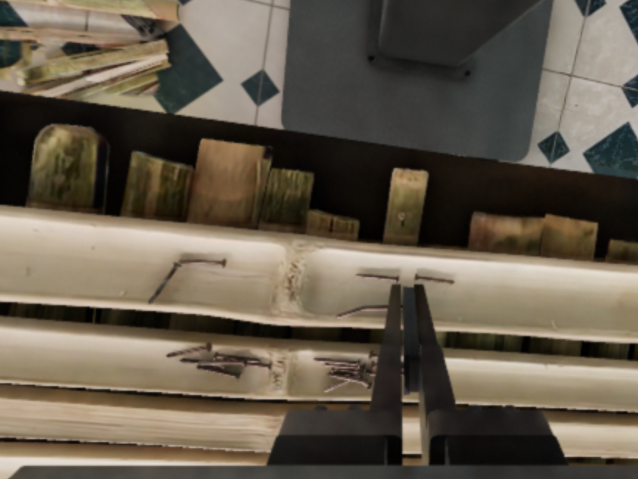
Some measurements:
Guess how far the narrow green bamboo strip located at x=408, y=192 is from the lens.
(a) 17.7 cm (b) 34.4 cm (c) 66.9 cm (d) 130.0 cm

a

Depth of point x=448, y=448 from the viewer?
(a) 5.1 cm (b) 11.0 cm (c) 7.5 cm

c

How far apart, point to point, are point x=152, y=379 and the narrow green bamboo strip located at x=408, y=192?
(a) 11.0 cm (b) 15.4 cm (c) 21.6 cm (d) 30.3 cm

b

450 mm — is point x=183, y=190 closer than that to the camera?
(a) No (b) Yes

b

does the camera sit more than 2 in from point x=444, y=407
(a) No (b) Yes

b

